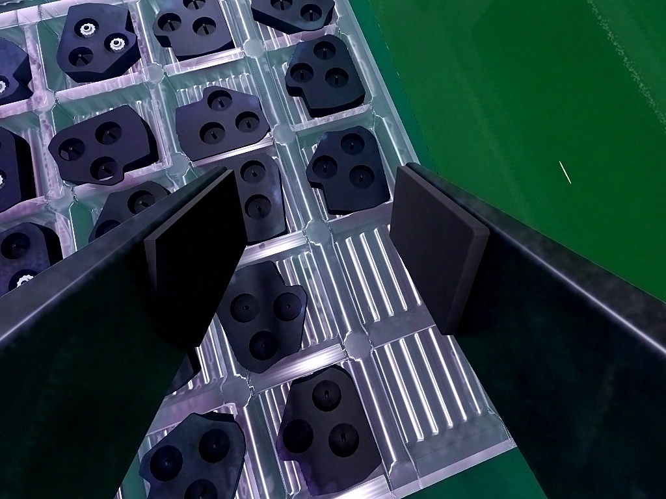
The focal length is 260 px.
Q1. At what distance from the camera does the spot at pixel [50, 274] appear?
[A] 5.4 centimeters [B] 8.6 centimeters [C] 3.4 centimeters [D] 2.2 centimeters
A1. C

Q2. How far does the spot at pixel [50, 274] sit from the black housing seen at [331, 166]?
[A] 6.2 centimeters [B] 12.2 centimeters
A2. B

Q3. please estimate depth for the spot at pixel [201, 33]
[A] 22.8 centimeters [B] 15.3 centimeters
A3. B

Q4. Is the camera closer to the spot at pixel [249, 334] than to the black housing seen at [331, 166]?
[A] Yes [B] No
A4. A

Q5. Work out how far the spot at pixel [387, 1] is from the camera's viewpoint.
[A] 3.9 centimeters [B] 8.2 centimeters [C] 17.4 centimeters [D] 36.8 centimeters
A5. C

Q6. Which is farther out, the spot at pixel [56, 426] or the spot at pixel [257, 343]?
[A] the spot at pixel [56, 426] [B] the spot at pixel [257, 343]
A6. B

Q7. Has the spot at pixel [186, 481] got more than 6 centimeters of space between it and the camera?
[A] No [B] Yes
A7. B

